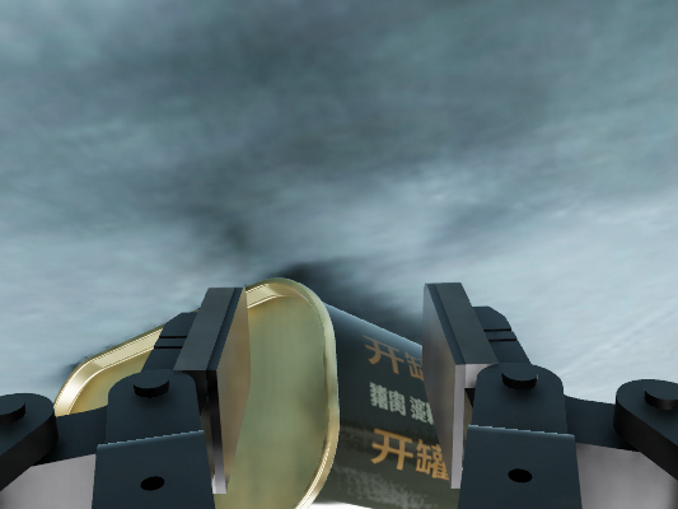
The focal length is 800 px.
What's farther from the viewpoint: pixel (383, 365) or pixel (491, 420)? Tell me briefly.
Pixel (383, 365), by depth.
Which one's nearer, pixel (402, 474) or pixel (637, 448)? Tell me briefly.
Pixel (637, 448) is closest.
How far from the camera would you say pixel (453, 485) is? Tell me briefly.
Looks like 5.0 in.
